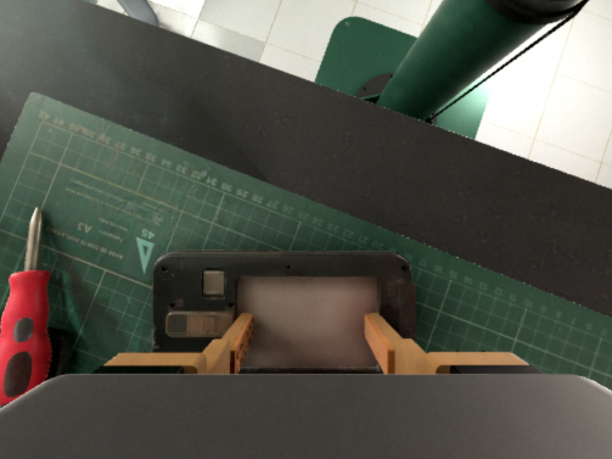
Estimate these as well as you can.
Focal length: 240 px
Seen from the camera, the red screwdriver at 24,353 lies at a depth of 12.1 cm.
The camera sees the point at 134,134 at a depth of 14.0 cm.
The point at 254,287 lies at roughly 13.2 cm from the camera.
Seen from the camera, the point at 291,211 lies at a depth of 14.6 cm.
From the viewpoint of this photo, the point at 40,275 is 13.2 cm away.
